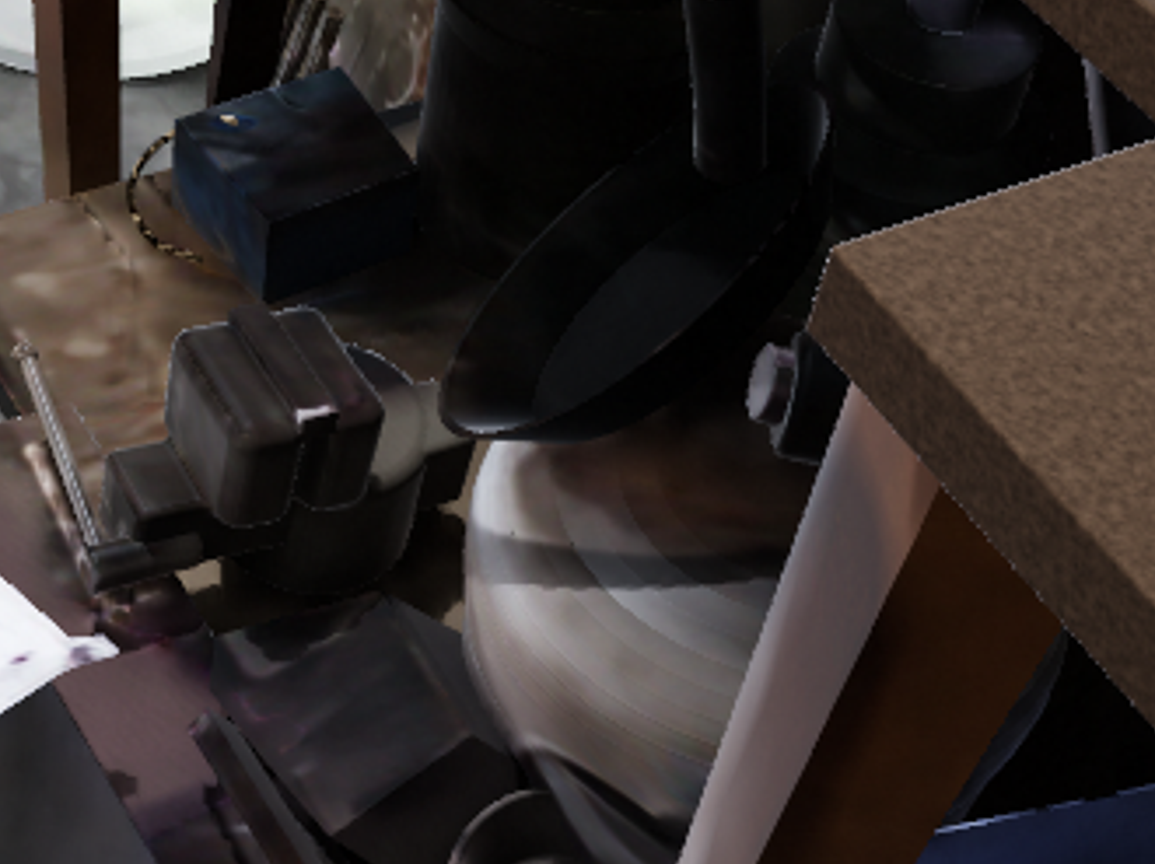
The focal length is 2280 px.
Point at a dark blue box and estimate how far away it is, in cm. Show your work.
Location: (295, 232)
Edges: (189, 224), (402, 145)
Span in pixels = √((402 − 189)² + (224 − 145)²) = 227 px
Real span ≈ 15.1 cm
Depth = focal length × real span ÷ span in pixels = 2280 × 15.1 ÷ 227 = 151.7 cm
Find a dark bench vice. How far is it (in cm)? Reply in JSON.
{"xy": [243, 400], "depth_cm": 114.8}
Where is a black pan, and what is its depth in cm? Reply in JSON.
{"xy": [540, 376], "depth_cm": 115.8}
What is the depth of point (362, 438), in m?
1.17
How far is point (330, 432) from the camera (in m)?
1.16
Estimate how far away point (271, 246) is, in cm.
141.1
